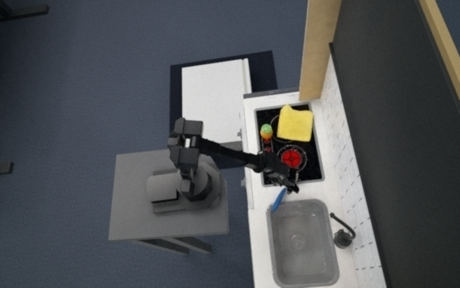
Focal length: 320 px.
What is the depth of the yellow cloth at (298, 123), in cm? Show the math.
Actual span ≈ 11.1 cm
Opposite edges: (279, 120), (311, 125)
Apparent span = √((311 − 279)² + (125 − 120)²) = 32 px
Distance = focal length × actual span ÷ apparent span = 320 × 11.1 ÷ 32 = 111.0 cm
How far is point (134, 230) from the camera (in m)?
1.015
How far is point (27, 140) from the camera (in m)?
2.202
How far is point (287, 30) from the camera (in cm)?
224.1
